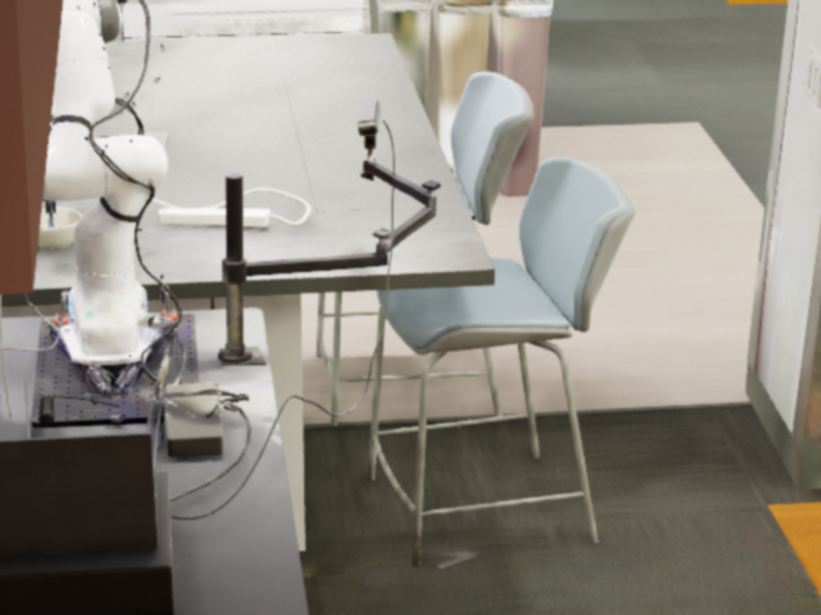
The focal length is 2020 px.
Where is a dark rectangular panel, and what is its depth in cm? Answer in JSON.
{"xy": [117, 471], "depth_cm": 297.4}
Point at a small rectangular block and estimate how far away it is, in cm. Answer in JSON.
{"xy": [184, 424], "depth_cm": 358.5}
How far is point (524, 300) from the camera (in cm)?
516.0
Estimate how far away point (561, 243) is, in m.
5.19
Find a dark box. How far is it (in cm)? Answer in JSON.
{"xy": [2, 592], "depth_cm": 302.6}
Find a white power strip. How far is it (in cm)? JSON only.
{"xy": [182, 217], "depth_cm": 459.0}
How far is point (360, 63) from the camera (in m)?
5.72
